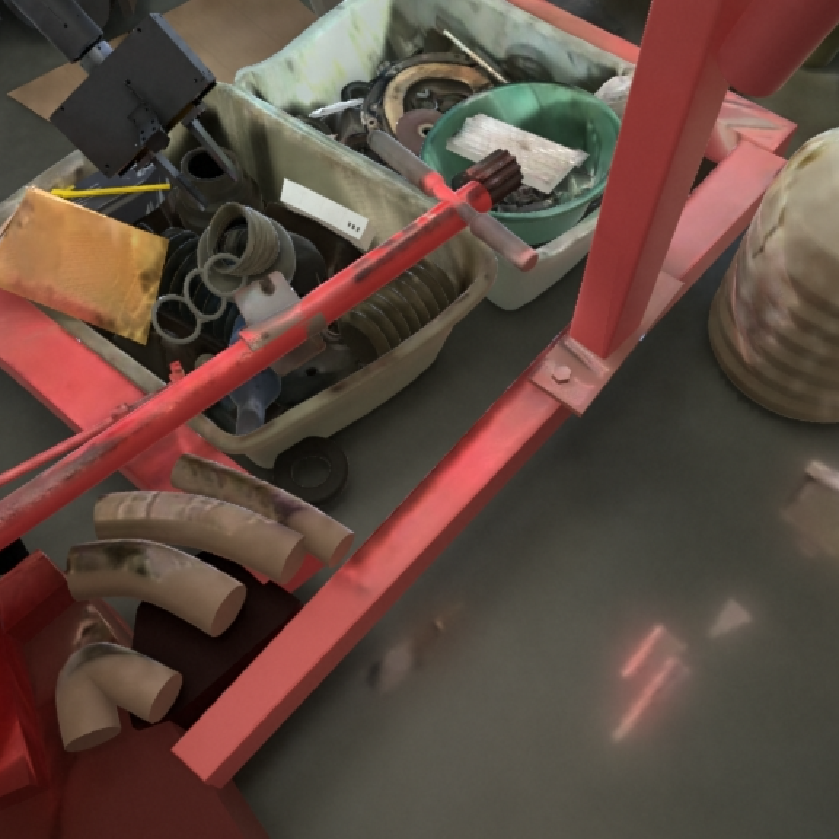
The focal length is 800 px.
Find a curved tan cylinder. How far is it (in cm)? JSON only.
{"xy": [270, 513], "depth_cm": 72.9}
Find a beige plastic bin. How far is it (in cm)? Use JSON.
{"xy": [340, 398], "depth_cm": 86.2}
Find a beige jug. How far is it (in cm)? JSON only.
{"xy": [804, 334], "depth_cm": 88.7}
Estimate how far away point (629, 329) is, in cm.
86.0
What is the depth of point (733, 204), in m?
0.990
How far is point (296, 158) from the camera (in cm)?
105.9
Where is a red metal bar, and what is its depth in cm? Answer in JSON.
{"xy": [260, 344], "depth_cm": 78.8}
